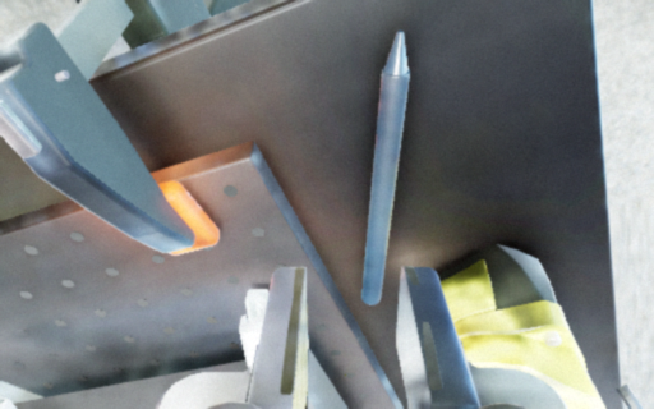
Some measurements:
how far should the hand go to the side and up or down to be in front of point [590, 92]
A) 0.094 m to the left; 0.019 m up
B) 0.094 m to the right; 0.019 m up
B
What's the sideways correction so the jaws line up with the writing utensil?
0.018 m to the right
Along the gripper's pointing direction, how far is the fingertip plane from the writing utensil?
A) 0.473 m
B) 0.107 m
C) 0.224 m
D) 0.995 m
B
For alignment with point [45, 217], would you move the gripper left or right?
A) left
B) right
A
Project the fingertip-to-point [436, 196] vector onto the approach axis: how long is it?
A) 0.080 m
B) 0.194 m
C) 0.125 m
C
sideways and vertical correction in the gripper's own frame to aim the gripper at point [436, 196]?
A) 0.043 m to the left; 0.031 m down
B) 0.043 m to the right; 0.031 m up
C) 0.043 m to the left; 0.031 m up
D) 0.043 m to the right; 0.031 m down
D
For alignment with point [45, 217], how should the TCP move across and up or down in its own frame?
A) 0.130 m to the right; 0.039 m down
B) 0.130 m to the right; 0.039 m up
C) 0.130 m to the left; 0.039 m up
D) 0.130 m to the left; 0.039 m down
D
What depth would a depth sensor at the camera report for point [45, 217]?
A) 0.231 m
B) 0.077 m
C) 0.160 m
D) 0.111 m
A
